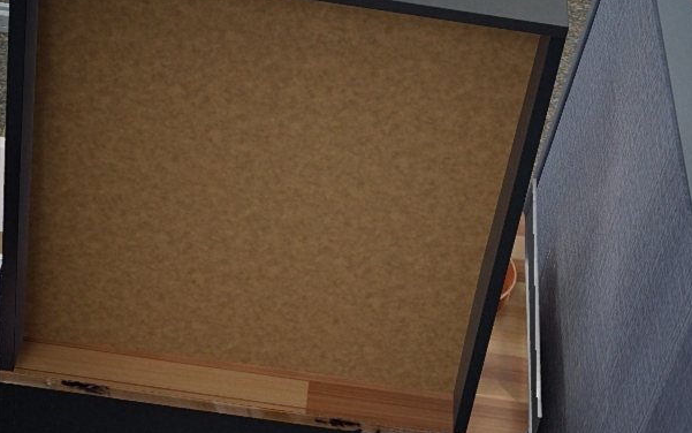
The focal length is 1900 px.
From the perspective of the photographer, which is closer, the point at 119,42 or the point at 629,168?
the point at 119,42

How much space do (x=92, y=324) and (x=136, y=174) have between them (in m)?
0.146

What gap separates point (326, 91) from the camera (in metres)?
1.260

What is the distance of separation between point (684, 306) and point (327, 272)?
277 mm

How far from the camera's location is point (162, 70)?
49.46 inches

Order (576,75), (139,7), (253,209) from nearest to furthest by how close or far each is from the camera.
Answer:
(139,7), (253,209), (576,75)

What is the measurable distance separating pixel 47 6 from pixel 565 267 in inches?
20.84

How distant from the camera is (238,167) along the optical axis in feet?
4.276

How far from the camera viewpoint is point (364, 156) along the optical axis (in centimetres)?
129.2

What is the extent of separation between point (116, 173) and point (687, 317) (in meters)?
0.403

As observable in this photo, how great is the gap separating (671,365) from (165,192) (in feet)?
1.210

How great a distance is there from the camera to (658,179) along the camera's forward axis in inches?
51.97

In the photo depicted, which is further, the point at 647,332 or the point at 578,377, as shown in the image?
the point at 578,377

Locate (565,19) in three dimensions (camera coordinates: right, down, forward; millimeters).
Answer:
(136, -122, 1174)

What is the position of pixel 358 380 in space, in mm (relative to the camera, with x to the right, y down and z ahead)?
(9, 123, 1421)

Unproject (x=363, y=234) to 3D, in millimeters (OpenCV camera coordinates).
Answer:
(12, 13, 1334)

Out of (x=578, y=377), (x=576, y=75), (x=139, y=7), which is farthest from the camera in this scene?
(x=576, y=75)

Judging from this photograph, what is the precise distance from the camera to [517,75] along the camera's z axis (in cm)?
124.2

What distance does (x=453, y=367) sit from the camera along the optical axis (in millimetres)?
1407

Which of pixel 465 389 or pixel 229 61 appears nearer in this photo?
pixel 229 61

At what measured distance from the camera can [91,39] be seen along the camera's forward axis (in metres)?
1.243

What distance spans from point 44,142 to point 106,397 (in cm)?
21.4

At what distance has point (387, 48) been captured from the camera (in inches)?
48.68
